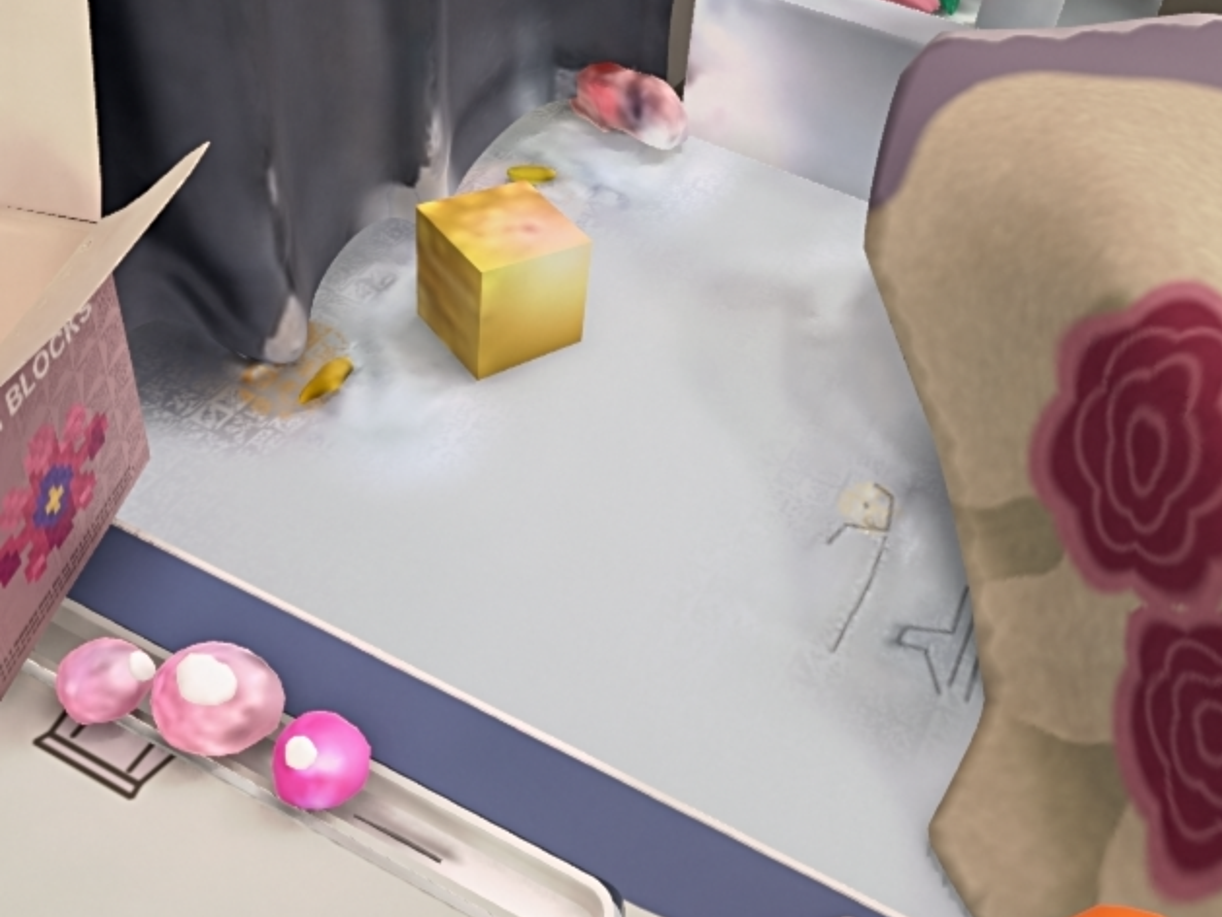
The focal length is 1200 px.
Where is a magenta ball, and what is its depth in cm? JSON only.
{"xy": [325, 778], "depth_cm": 32.2}
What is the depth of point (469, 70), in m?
0.925
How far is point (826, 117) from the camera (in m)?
1.082
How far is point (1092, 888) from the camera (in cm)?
59.9
